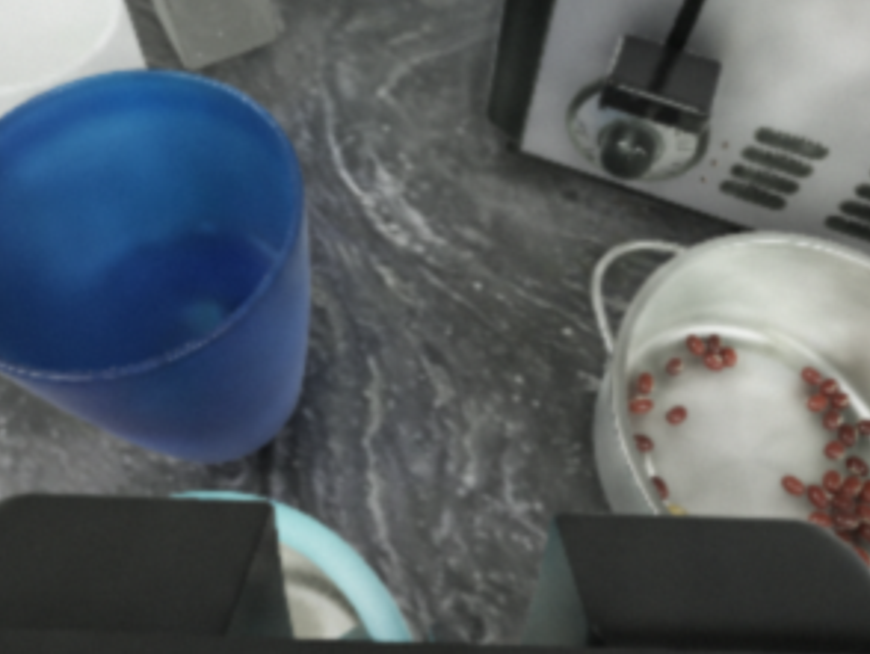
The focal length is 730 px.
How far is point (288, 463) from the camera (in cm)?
25.4
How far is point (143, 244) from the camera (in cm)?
24.0
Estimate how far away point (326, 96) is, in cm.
34.4
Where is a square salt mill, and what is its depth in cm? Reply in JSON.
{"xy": [217, 1], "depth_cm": 32.6}
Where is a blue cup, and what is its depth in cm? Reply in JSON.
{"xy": [140, 288], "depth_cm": 25.1}
